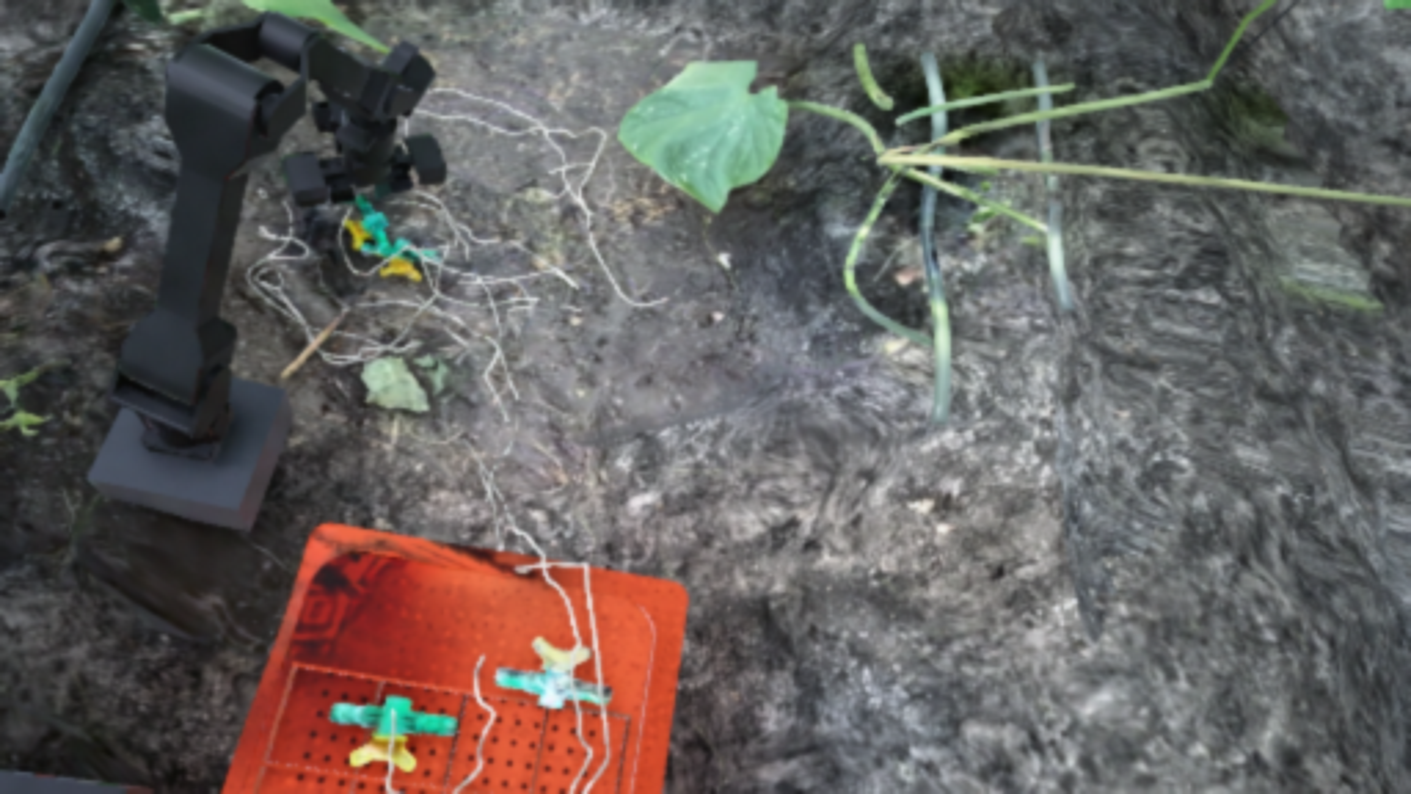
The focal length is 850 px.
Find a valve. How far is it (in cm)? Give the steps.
Location: (558, 679)
Edges: (540, 705), (563, 651)
Size in pixels = sqrt((563 - 540)^2 + (705 - 651)^2) = 59 px
True size ≈ 4.8 cm
Distance = focal length * true size / size in pixels = 850 * 4.8 / 59 = 69.2 cm
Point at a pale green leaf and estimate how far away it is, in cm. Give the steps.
Location: (398, 387)
Edges: (363, 378), (418, 385)
Size in pixels = sqrt((418 - 363)^2 + (385 - 378)^2) = 55 px
True size ≈ 6.7 cm
Distance = focal length * true size / size in pixels = 850 * 6.7 / 55 = 103.5 cm
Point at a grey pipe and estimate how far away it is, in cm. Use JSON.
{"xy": [64, 75], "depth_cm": 98.2}
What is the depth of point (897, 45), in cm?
119.3
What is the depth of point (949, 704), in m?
0.887
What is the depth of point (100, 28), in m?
1.028
